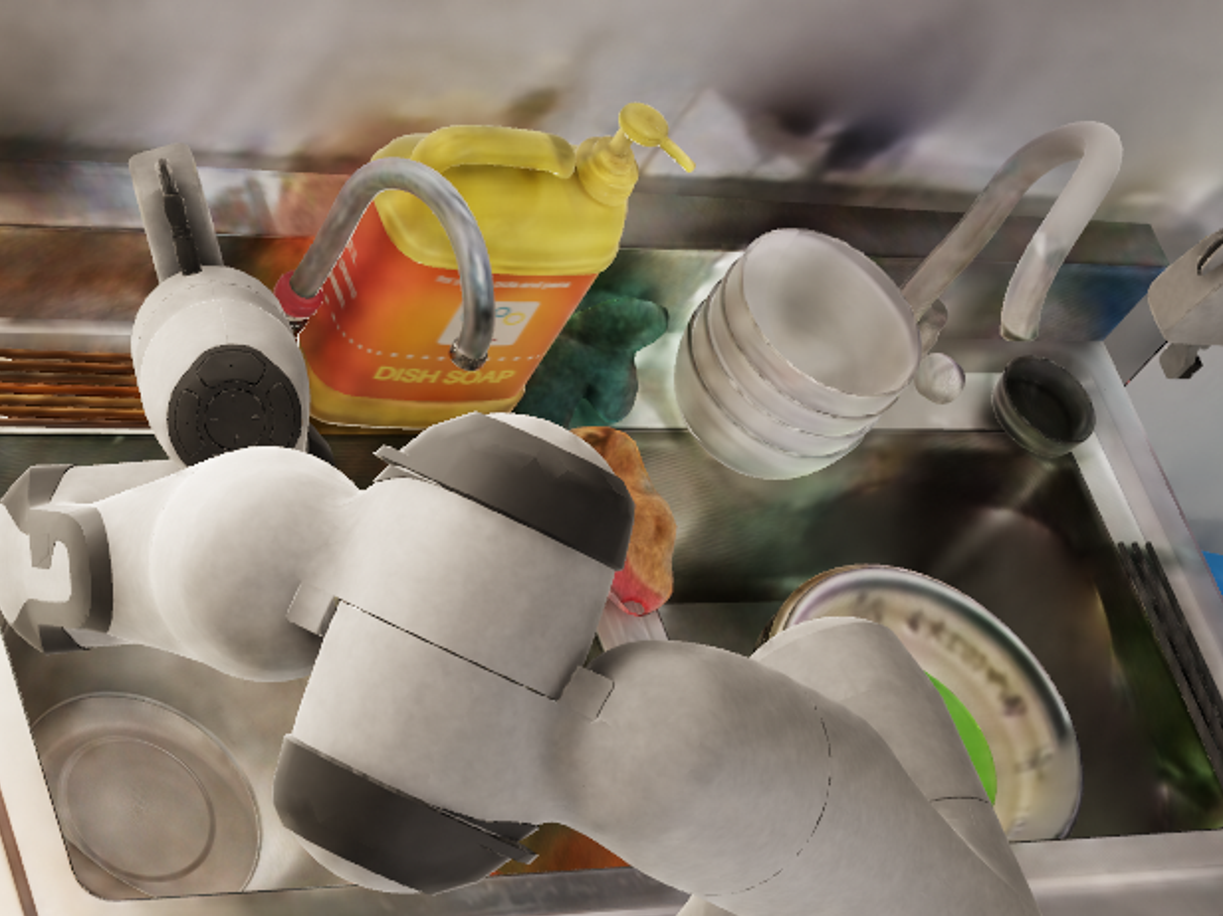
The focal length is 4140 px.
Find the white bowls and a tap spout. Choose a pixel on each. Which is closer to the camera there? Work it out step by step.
White bowls: at (803, 294), depth ≈ 267.6 cm
Tap spout: at (343, 221), depth ≈ 239.4 cm
Depths: 239.4 < 267.6
Closer to the camera: tap spout
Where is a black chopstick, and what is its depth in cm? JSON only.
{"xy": [1220, 704], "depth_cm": 275.2}
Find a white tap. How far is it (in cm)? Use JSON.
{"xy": [1071, 139], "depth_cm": 255.9}
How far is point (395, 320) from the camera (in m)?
2.45
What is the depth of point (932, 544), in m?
2.92
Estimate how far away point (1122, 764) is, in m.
2.79
